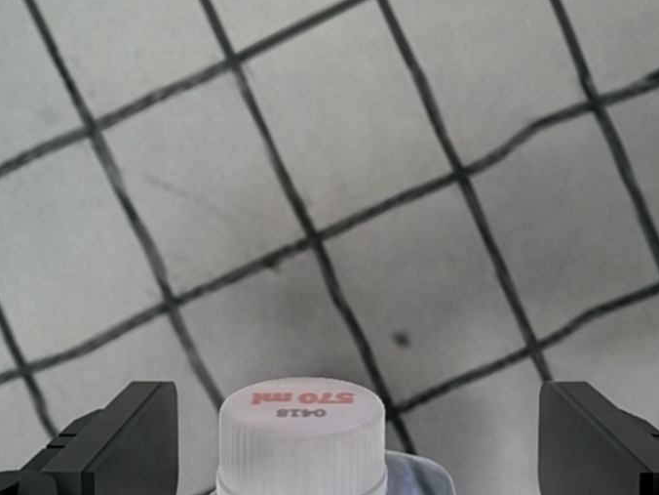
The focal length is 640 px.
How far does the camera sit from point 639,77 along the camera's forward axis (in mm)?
150

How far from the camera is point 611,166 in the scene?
153 mm

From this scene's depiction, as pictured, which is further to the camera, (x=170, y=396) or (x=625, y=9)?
(x=625, y=9)

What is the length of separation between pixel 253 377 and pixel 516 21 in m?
0.106

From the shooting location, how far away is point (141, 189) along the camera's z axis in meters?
0.155

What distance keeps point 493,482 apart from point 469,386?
0.083 ft

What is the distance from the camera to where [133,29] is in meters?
0.151

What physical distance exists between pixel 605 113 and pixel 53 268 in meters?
0.138

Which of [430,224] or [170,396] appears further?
[430,224]

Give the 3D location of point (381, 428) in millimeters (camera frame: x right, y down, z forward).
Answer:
(10, 33, 119)

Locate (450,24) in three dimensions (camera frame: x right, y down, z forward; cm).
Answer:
(2.9, -5.3, 15.0)

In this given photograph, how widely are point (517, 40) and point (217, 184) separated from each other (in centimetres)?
7.9

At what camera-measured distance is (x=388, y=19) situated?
0.150m

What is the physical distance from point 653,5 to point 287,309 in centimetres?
11.4

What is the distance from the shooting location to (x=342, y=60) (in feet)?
0.496

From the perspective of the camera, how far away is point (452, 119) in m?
0.153

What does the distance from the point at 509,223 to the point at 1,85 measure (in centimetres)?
12.6

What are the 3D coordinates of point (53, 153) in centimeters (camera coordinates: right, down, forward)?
(-6.6, -2.2, 15.4)

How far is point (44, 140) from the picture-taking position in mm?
154

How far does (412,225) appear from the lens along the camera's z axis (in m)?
0.156
